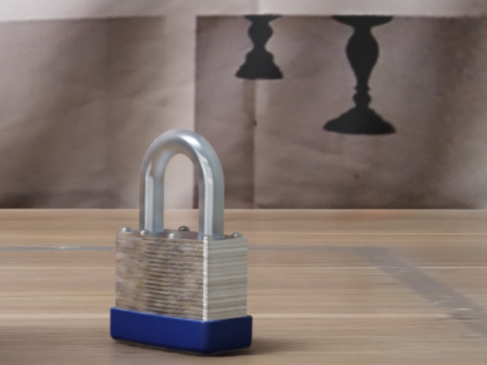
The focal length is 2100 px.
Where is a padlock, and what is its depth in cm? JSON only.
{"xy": [199, 294], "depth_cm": 71.9}
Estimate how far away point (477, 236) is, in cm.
116.1
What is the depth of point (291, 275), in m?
0.966
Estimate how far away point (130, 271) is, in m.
0.744
